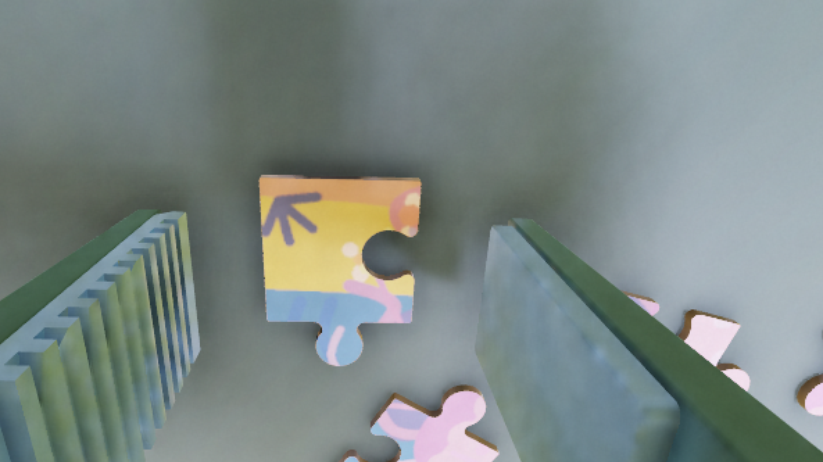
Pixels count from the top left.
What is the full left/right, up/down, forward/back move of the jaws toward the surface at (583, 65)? 4.4 centimetres to the right, 3.2 centimetres up and 2.2 centimetres forward
